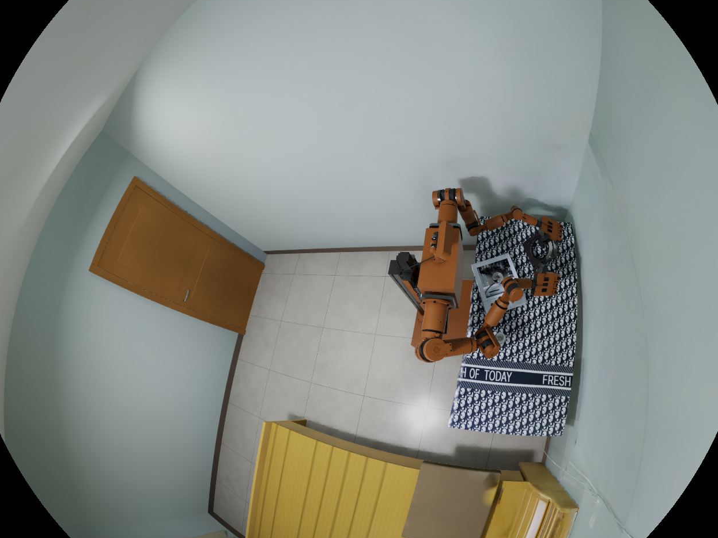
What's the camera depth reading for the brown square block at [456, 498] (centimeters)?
118.8
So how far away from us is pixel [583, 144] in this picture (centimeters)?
105.6
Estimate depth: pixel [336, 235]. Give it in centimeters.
276.7
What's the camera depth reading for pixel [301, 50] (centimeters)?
98.7
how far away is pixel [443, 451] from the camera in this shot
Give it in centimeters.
183.4
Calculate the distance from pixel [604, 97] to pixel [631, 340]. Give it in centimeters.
107.5
